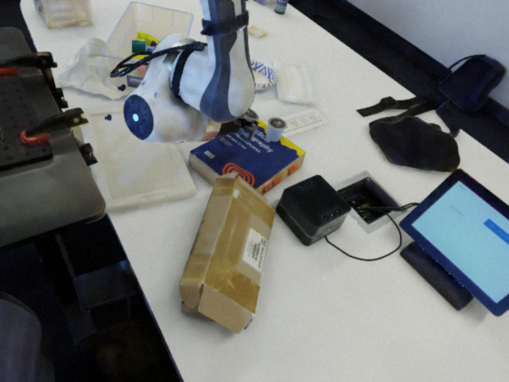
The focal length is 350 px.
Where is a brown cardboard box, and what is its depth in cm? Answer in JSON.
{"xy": [233, 294], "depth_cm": 59.2}
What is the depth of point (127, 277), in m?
0.791
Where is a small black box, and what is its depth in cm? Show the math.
Location: (305, 212)
Opposite edges: (292, 185), (332, 232)
Apparent span = √((332 - 292)² + (232 - 185)²) = 62 px
True span ≈ 14.0 cm
Depth = focal length · true span / apparent span = 350 · 14.0 / 62 = 79.0 cm
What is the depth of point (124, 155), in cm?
83.8
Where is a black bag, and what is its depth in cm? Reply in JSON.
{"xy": [394, 135], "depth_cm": 104.3}
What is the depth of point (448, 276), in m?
0.781
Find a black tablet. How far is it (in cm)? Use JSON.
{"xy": [471, 216], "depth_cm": 74.3}
